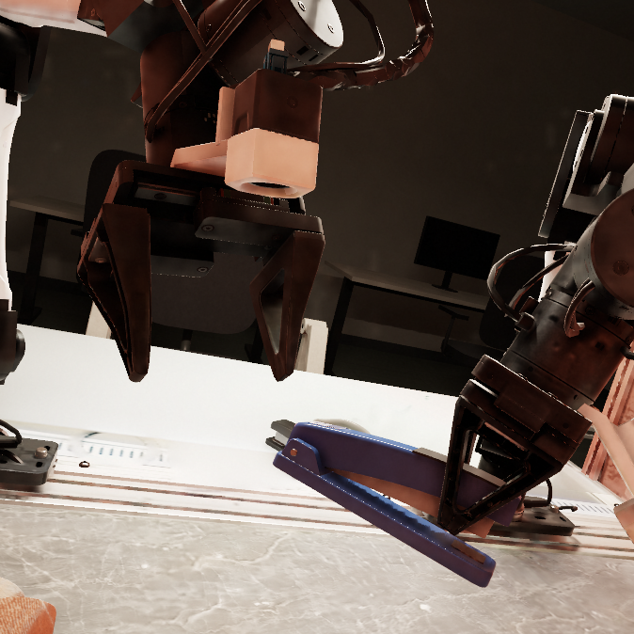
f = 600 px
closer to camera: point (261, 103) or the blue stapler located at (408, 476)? point (261, 103)
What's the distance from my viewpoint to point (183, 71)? 344 mm
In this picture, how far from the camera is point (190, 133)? 328 mm
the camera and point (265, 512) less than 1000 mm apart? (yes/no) yes
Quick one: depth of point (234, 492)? 671 mm
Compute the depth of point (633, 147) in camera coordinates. 327 mm
